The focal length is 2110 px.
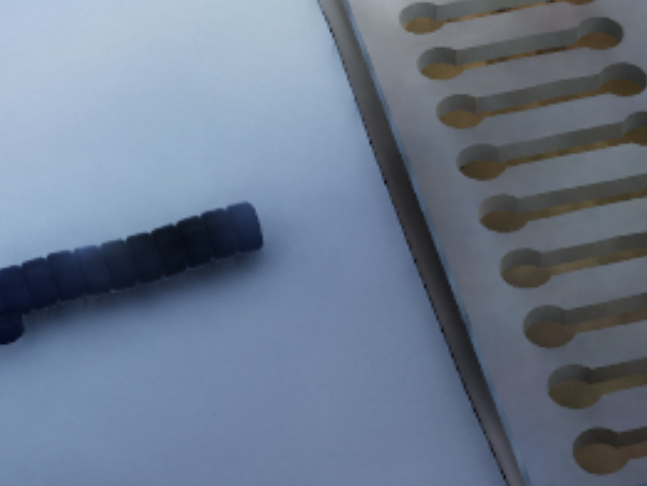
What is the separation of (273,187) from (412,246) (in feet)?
0.115

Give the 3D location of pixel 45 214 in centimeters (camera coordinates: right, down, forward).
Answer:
(-5.9, -0.6, 44.9)

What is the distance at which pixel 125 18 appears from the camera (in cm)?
49.0

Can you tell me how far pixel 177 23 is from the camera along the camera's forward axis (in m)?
0.488

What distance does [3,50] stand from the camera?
48.4 centimetres

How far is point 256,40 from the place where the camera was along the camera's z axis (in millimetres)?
483

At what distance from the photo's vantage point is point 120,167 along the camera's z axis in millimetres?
457

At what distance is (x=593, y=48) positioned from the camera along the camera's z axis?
0.475 metres

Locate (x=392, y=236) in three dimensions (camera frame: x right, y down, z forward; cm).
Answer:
(1.4, -0.1, 44.0)

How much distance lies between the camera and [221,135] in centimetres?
46.3

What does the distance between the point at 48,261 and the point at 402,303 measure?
0.072 metres

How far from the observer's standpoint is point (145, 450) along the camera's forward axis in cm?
40.6
